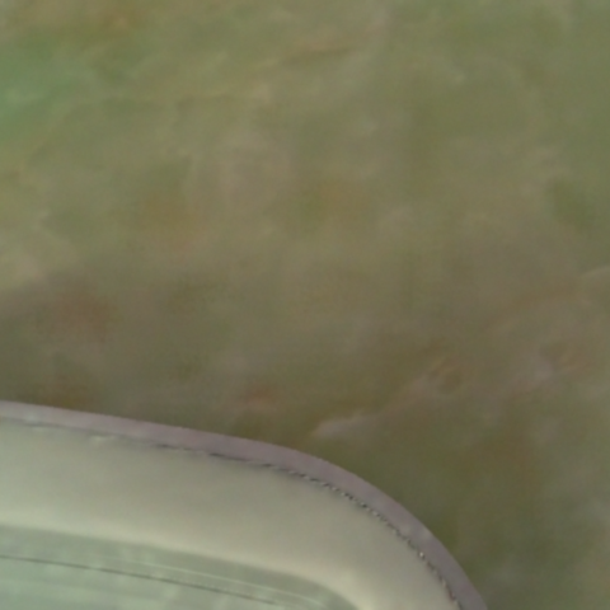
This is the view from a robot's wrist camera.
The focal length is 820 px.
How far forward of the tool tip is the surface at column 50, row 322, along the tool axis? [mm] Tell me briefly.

120 mm or so.

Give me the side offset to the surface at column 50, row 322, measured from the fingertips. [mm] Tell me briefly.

My estimate is 92 mm left.

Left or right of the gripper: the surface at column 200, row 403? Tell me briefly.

The answer is left.

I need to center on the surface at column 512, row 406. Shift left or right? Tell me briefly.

Hmm, right.

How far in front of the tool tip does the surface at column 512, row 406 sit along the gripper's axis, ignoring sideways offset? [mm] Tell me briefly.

The surface at column 512, row 406: 94 mm.

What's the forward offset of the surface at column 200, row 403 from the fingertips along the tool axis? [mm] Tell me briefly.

98 mm from the fingertips.

